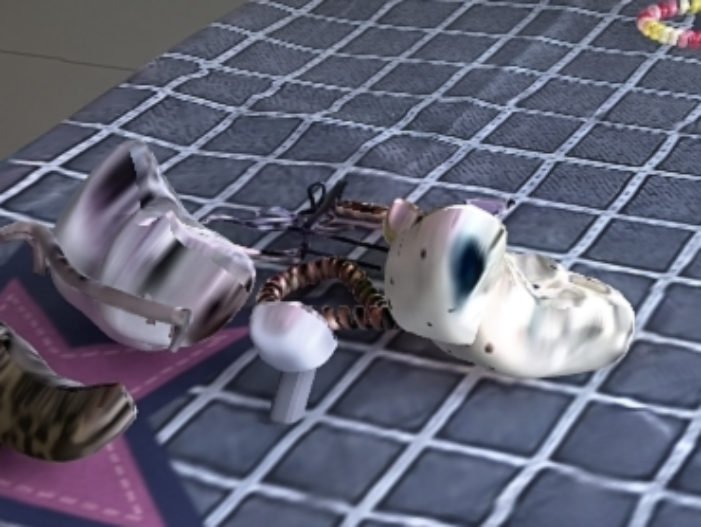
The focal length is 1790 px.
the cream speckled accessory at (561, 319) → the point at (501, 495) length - 7.4 centimetres
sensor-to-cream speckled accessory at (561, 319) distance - 59.1 centimetres
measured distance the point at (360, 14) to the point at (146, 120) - 16.9 centimetres
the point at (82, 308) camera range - 63.3 centimetres
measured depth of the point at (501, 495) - 54.5 centimetres
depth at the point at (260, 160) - 78.3 centimetres
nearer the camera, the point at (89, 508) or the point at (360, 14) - the point at (89, 508)
